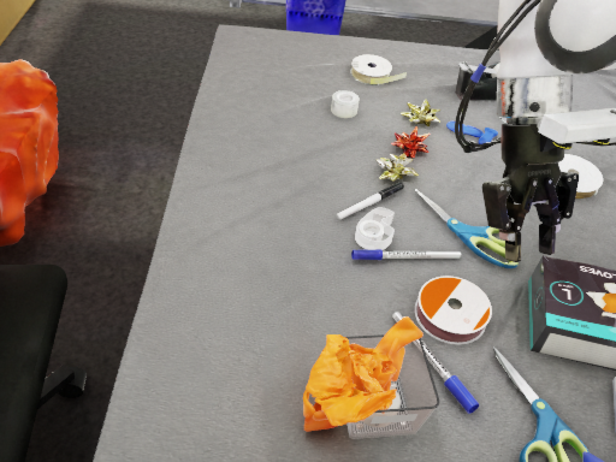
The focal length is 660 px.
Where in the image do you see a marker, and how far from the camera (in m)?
[452, 255], 0.979 m

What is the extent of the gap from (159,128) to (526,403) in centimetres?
182.3

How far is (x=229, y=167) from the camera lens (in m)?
1.10

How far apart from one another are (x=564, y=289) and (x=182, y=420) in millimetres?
524

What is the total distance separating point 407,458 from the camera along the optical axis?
752 mm

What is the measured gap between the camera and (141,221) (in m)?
2.00

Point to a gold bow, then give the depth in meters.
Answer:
(395, 167), 1.114 meters

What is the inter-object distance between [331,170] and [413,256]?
9.09 inches

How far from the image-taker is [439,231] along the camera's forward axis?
1028mm

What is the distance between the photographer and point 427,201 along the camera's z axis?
3.487 ft

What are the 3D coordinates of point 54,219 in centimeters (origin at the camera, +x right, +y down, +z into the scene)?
(-76.2, -3.4, 198.0)

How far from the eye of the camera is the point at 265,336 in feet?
2.81

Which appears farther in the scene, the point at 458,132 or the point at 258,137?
the point at 258,137

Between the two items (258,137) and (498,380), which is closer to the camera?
(498,380)

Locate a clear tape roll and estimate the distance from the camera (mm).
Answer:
(372, 236), 977 mm

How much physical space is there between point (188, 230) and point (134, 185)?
1205 millimetres

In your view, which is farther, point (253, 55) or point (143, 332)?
point (253, 55)

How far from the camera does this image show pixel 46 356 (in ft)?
3.71

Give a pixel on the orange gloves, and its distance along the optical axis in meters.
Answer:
(345, 389), 0.710 meters

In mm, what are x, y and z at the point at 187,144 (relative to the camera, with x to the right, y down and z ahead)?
(-208, -148, 1130)

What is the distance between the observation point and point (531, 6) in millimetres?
715
